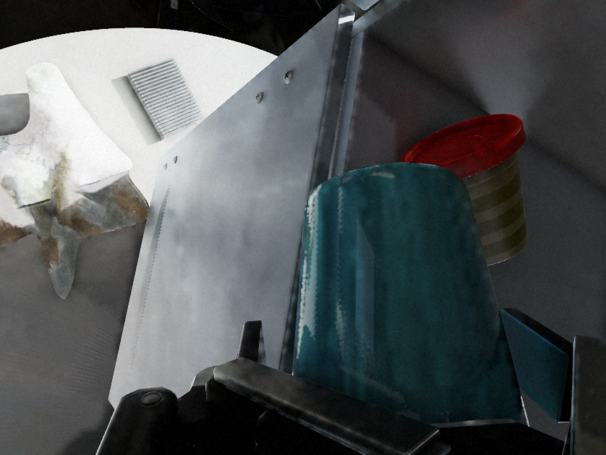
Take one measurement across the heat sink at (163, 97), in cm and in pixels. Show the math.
Real size ≈ 6.2 cm
Edges: (144, 108), (188, 85)
Size in the image = √((188 - 144)² + (108 - 85)²) = 50 px
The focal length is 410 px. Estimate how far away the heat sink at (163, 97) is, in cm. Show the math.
Distance from the camera = focal length · real size / size in the image = 410 · 6.2 / 50 = 50.8 cm
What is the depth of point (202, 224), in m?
0.279
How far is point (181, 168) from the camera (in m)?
0.353
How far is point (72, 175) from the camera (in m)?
0.389
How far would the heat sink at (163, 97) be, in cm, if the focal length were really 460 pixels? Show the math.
Distance from the camera = focal length · real size / size in the image = 460 · 6.2 / 50 = 57.0 cm
